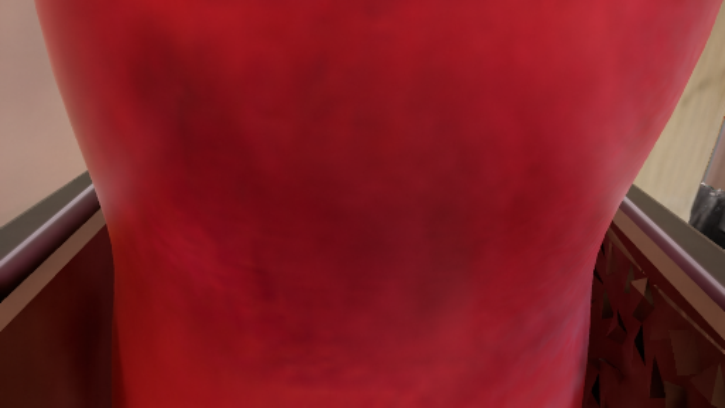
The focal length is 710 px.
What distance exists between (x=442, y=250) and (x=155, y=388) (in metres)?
0.029

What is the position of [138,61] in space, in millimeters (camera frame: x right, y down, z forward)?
(-11, -7, 34)

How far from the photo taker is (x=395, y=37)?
29mm

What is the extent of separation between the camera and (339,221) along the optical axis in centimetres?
3.8

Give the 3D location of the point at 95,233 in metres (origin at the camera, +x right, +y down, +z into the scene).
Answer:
(-0.025, 0.003, 0.066)

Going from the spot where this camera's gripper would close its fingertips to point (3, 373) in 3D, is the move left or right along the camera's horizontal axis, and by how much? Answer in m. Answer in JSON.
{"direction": "left", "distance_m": 0.024}

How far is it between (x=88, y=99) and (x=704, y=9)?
0.033 m

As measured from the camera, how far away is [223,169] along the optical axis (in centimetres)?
3.6

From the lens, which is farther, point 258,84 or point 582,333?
point 582,333

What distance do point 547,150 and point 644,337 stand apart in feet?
0.104

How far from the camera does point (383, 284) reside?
0.140ft

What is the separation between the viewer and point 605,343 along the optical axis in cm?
6.9

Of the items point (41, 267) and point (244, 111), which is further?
point (41, 267)

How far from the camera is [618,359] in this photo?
2.61 inches

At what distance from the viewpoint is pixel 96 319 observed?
6.6 centimetres

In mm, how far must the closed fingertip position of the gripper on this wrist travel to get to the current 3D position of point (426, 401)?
34

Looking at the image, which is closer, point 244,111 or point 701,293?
point 244,111

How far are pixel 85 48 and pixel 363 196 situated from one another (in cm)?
1.6

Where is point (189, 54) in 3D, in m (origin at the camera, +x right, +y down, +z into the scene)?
(-0.008, -0.007, 0.032)

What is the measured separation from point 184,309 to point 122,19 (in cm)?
2.3

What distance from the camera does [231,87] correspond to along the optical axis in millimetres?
32

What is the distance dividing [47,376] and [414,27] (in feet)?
0.141

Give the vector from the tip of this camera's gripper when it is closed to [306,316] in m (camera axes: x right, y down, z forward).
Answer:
(-0.003, -0.002, -0.040)

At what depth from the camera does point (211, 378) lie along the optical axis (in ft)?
0.172
